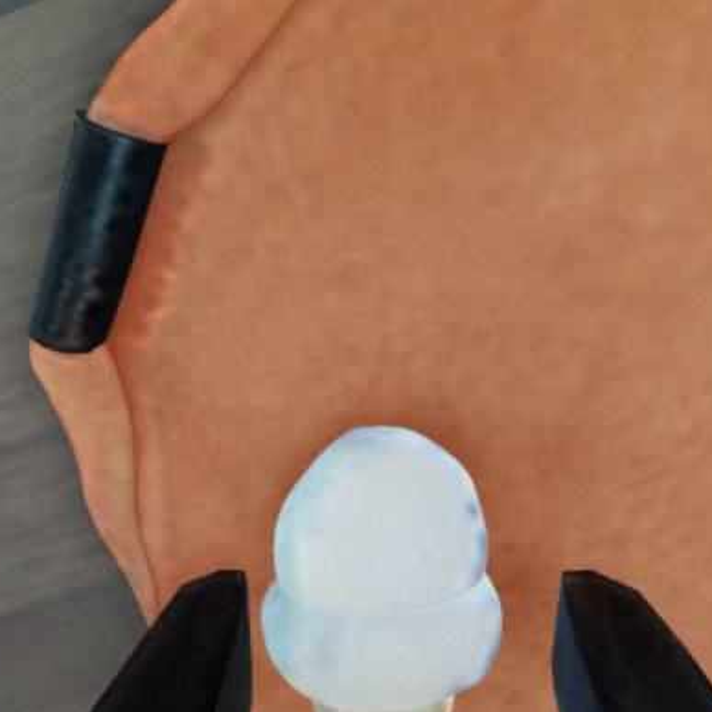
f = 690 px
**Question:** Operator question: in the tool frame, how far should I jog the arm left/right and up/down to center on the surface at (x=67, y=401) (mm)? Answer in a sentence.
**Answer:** In the tool frame, pointing the fingers straight at the surface at (x=67, y=401) calls for a shift of 61 mm to the left and 35 mm up.

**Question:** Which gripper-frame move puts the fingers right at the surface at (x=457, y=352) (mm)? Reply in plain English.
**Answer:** Should be 11 mm to the right, 41 mm up and 23 mm forward.

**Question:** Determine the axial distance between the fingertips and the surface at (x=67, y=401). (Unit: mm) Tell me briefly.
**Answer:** 16 mm more.

